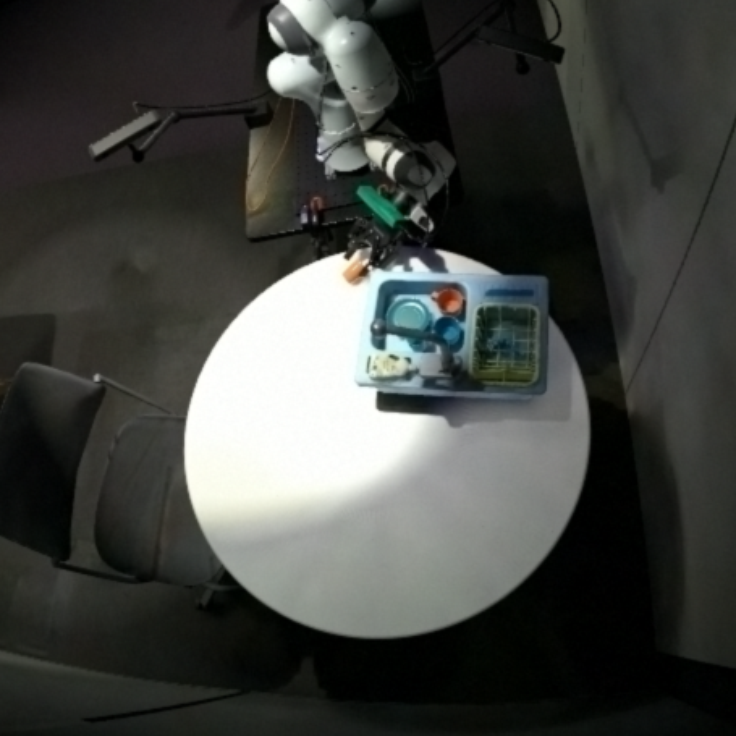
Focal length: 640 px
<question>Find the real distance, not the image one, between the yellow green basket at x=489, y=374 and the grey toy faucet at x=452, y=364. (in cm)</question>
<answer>9 centimetres</answer>
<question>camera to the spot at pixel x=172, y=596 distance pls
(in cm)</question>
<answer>238 centimetres</answer>
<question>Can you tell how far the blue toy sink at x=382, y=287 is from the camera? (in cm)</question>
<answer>140 centimetres</answer>
